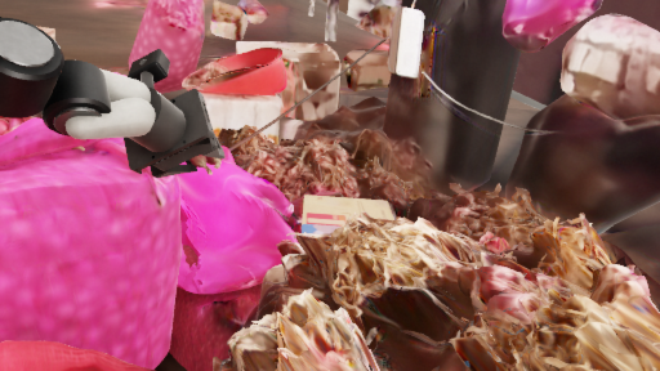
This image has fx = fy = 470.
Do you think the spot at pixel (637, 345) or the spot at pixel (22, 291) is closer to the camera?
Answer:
The spot at pixel (637, 345)
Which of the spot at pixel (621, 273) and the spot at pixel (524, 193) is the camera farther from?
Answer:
The spot at pixel (524, 193)
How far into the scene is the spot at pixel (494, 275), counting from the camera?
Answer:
16.6 in
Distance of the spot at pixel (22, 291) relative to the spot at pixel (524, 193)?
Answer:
39.5 in
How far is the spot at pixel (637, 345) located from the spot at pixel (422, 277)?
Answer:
7.3 in
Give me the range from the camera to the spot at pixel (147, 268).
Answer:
27.6 in
